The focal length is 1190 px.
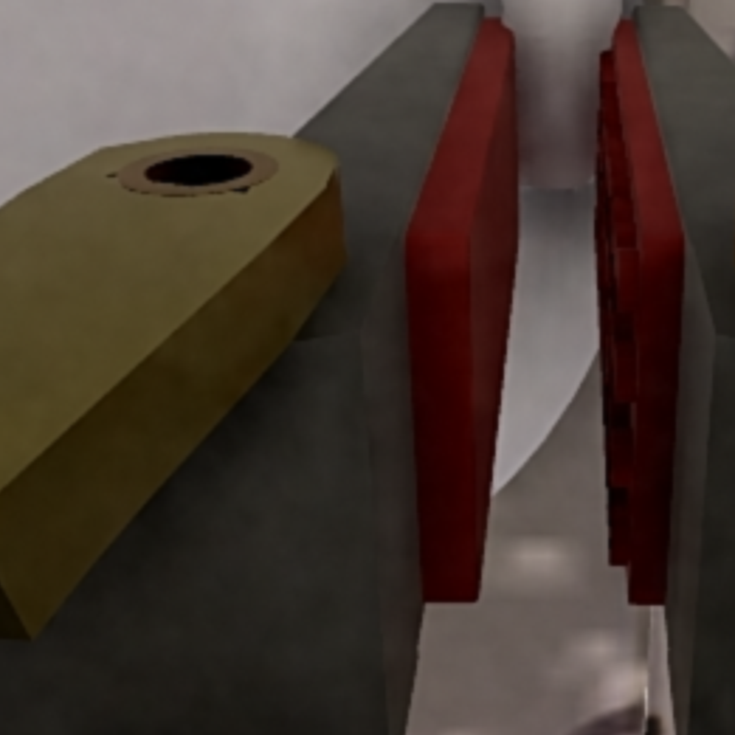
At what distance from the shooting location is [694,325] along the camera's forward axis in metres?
0.05

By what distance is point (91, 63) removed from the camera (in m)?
0.13

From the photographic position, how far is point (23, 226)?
0.140ft

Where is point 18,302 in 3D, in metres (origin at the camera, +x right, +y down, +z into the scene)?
(-0.010, -0.002, 0.037)

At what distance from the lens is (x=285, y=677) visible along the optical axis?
0.168ft

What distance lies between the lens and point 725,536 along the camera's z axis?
4.6 cm

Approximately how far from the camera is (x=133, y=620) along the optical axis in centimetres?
5.1

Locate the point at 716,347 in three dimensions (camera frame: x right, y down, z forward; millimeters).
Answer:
(13, -1, 43)

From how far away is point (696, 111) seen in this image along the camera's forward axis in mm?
70

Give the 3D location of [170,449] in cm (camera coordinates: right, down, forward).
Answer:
(-0.5, 0.2, 3.5)

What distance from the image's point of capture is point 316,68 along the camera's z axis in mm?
120

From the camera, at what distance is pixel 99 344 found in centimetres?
3.4
